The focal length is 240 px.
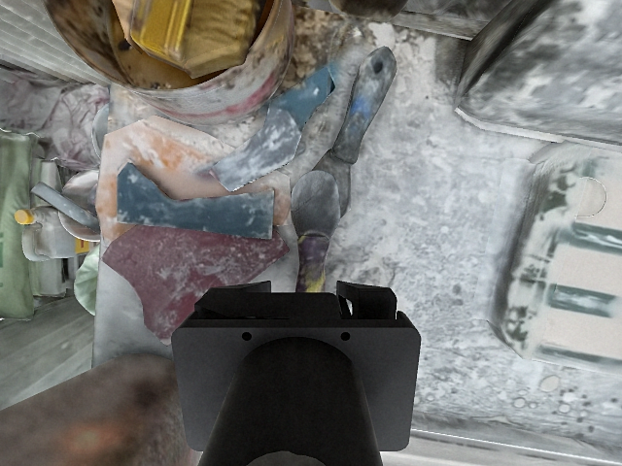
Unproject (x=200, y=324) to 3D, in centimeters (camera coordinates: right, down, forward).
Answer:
(-4.5, 3.8, 9.7)

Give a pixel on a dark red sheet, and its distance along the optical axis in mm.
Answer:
(162, 279), 259 mm

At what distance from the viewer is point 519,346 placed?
0.263 metres

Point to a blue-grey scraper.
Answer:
[288,121]

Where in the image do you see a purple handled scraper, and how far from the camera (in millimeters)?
(320, 217), 253 millimeters

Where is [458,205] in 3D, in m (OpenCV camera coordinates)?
(0.164, -0.031, 0.263)

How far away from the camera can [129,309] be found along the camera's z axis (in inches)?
11.09

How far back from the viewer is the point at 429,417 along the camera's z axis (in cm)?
29.2

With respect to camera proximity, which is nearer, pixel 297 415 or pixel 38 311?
pixel 297 415

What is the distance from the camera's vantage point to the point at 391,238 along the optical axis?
26.8 centimetres

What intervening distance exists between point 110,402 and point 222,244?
161 millimetres

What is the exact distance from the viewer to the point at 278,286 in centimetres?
27.7

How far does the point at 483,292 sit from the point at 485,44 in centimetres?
24.9

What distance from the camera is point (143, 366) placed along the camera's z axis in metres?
0.258

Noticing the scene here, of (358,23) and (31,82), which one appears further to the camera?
(31,82)

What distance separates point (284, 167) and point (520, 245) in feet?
0.868

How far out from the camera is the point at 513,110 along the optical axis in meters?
0.226

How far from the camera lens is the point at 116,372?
0.239 meters

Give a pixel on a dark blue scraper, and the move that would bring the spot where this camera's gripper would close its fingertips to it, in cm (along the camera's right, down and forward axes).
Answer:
[132,182], offset (-17.7, -9.9, 4.1)

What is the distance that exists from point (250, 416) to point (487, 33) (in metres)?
0.320

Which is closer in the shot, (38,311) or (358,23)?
(358,23)
